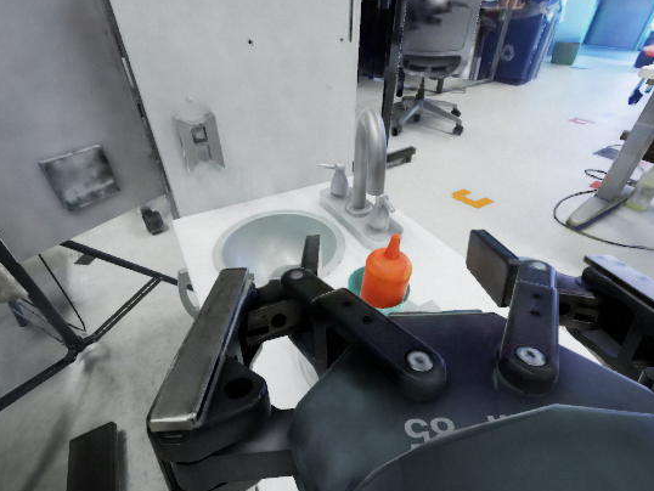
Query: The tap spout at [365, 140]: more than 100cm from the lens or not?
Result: no
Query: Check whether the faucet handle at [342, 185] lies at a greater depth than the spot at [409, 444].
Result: yes
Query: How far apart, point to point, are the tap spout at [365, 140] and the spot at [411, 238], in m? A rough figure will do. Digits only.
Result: 0.14
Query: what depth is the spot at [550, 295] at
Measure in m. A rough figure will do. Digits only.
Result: 0.09
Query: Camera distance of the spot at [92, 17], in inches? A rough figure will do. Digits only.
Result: 19
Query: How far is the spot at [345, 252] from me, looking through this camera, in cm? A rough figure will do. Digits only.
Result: 41
